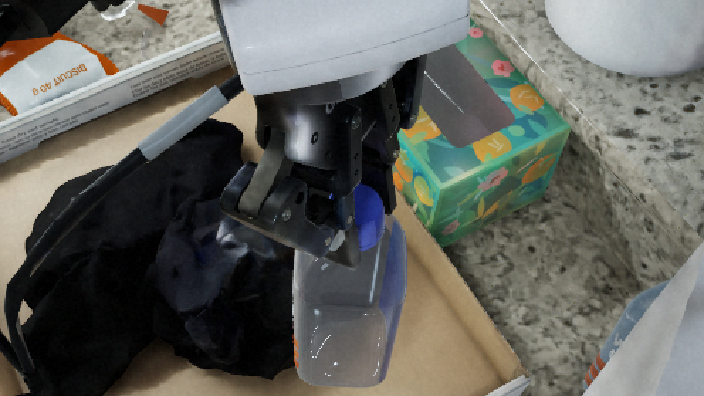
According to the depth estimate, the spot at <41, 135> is 70.3 centimetres from the camera.
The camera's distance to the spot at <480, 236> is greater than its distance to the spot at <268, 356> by 9.1 centimetres.
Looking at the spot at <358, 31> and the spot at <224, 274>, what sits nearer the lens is the spot at <358, 31>.
